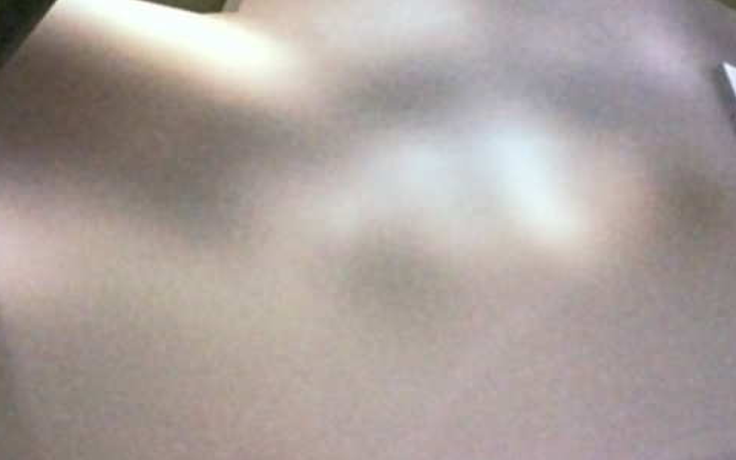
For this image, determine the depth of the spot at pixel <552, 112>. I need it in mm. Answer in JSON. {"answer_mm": 517}
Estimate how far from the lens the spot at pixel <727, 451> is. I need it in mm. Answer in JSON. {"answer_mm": 512}
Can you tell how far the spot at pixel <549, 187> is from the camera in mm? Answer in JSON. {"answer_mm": 509}
